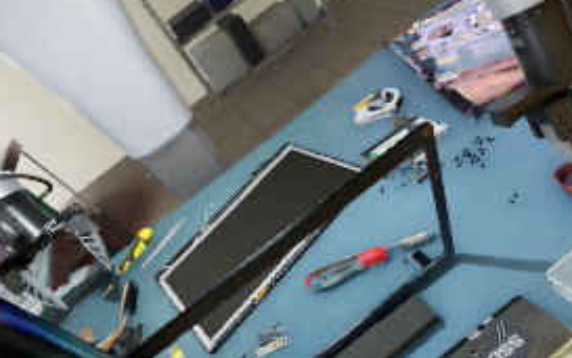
What's the distance from my viewpoint to the black screen bezel @ (162, 338) in millimetres? Answer: ~250 mm
What's the distance from my viewpoint to the laptop base shell @ (472, 97) in millimetres? Answer: ~577 mm
What's the distance from my viewpoint to pixel (185, 277) in millimetres? Answer: ~613 mm
What's the distance from my viewpoint to pixel (327, 208) in millimetres? Answer: ~258 mm
